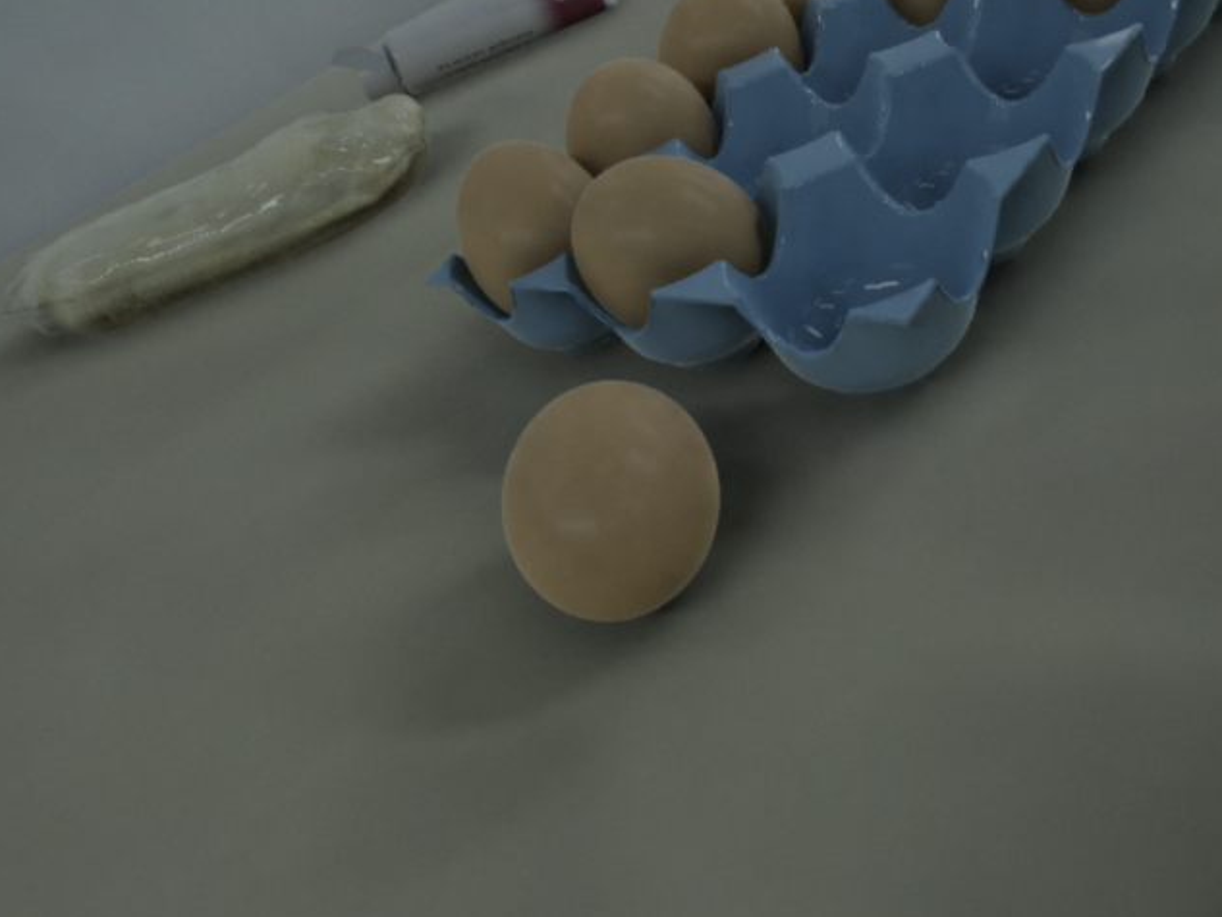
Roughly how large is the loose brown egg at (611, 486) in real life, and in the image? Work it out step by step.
Actual size ≈ 4.4 cm
Opposite edges: (611, 380), (611, 621)
Size in the image = 621 − 380 = 241 px
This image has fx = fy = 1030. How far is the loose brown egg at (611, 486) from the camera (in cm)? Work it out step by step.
Distance = focal length × actual size ÷ size in the image = 1030 × 4.4 ÷ 241 = 18.8 cm
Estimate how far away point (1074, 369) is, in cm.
20.5
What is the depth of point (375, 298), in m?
0.370
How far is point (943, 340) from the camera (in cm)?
20.2
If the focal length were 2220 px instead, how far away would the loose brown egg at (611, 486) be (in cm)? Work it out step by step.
Distance = focal length × actual size ÷ size in the image = 2220 × 4.4 ÷ 241 = 40.5 cm
